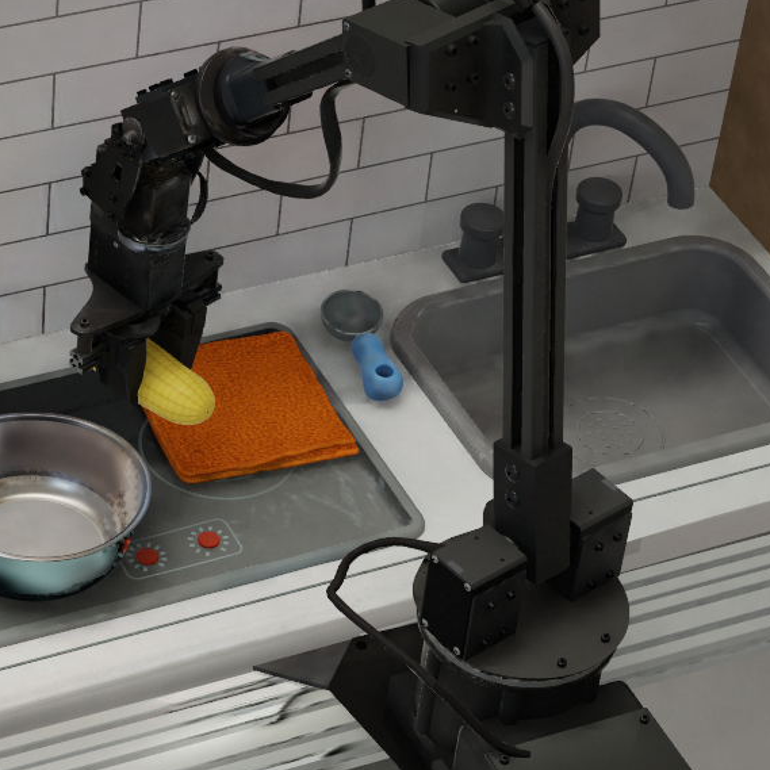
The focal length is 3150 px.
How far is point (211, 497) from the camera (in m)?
1.727
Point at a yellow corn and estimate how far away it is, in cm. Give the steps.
Pixel: (187, 397)
Edges: (152, 411), (186, 366)
Size in the image = √((186 − 152)² + (411 − 366)²) = 56 px
Physical size ≈ 3.0 cm
Distance from the camera = focal length × physical size ÷ size in the image = 3150 × 3.0 ÷ 56 = 168.8 cm
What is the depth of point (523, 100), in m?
1.325
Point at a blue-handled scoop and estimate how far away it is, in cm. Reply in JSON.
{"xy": [352, 309], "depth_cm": 185.5}
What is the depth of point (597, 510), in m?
1.458
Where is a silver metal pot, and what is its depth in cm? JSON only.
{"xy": [30, 513], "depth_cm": 170.5}
